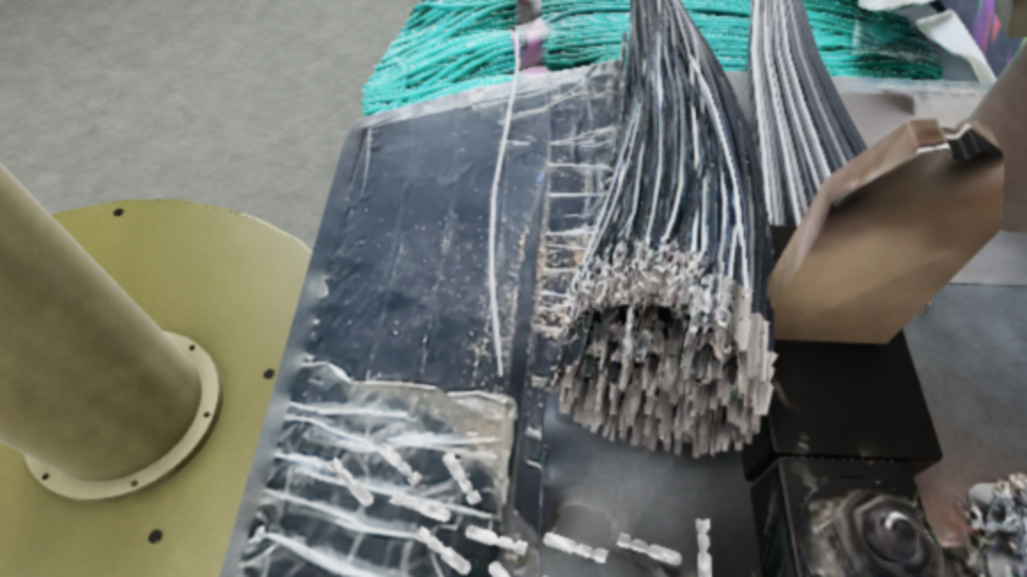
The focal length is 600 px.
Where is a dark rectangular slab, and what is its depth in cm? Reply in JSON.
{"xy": [431, 330], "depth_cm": 19.0}
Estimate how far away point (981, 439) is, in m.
0.174
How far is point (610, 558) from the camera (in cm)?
15.7
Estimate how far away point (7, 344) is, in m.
0.418
